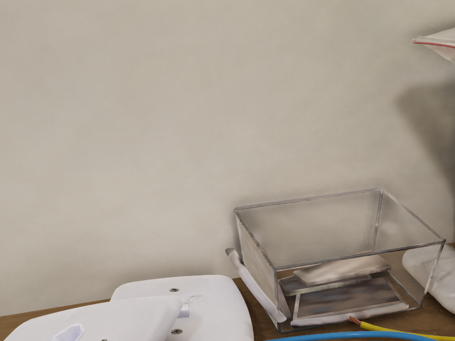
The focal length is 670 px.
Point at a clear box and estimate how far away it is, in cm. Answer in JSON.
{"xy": [299, 239], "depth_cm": 47.4}
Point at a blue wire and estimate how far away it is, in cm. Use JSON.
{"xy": [332, 337], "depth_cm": 40.4}
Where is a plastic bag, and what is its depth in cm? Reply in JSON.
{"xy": [450, 45], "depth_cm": 39.1}
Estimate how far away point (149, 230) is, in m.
0.448
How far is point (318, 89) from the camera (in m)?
0.432
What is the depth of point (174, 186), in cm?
43.7
